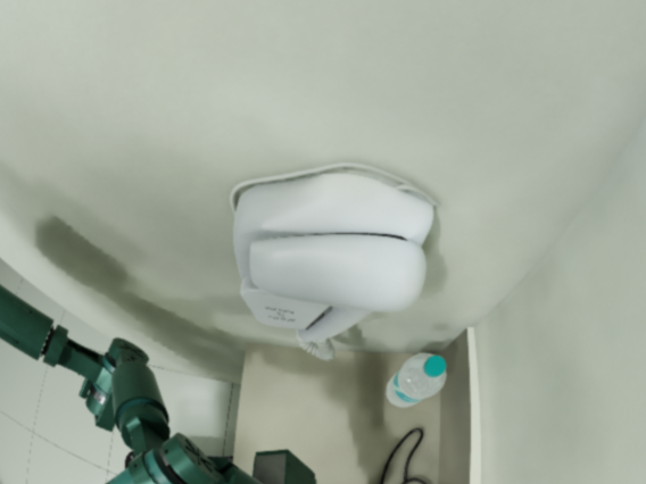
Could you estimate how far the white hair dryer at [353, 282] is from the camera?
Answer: approx. 257 mm
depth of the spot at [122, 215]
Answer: approx. 354 mm
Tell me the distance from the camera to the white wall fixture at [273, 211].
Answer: approx. 270 mm
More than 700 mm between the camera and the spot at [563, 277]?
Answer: no
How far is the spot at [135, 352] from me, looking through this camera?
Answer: approx. 424 mm
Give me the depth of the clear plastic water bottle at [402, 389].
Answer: approx. 524 mm
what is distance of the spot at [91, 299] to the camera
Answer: approx. 664 mm
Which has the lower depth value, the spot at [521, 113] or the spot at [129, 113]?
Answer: the spot at [521, 113]
